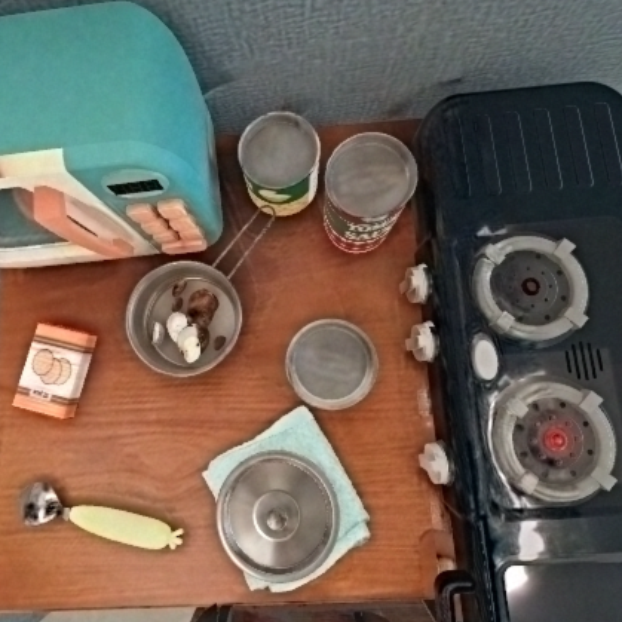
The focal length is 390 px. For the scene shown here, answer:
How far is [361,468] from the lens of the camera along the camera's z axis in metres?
0.323

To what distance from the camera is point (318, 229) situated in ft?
1.172

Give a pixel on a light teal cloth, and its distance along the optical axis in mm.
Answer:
(302,428), 320 mm

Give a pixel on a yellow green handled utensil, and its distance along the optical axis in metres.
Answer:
(138,527), 0.291 metres

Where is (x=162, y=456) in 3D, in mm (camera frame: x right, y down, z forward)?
(-129, 126, 319)

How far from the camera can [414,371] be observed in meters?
0.338

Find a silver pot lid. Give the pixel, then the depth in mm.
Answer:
[287, 501], 307 mm

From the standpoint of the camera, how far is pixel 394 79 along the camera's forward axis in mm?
338

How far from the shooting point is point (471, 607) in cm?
28.5

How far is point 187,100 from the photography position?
0.249 metres

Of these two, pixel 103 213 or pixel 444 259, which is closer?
pixel 103 213

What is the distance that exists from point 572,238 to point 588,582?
262 millimetres

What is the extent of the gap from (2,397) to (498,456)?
41.2cm

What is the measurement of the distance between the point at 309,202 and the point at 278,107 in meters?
0.089

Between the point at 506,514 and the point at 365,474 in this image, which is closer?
the point at 506,514

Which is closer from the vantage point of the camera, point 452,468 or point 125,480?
point 452,468

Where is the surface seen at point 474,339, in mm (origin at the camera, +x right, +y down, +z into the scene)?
(121, 22, 303)

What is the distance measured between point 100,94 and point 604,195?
0.363m

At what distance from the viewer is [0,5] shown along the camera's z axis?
0.230 metres

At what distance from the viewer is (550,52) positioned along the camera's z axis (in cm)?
33.2
